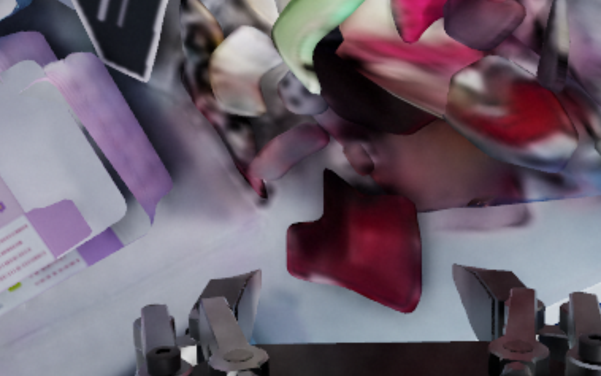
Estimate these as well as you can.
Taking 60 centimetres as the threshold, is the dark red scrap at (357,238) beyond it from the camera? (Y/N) N
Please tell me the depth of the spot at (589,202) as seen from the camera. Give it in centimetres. Around 27.1 centimetres.
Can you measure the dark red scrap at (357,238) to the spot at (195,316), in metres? Best guess: 0.122 metres.
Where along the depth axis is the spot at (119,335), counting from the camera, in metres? Close to 0.299 metres.
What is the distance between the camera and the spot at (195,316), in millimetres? About 161 millimetres.
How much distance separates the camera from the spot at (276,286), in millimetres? Roughly 289 millimetres.
